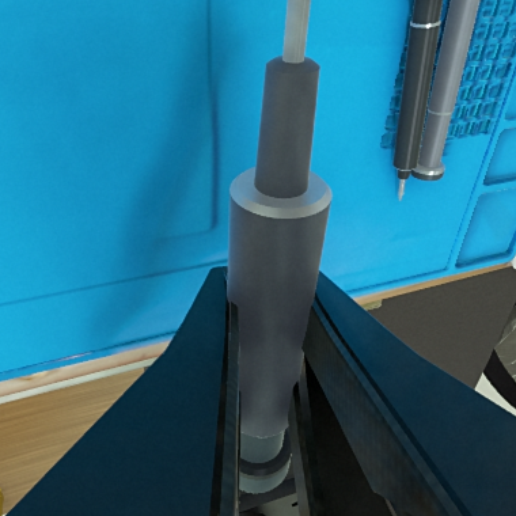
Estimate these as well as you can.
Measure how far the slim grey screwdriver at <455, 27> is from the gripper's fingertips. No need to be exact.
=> 15 cm
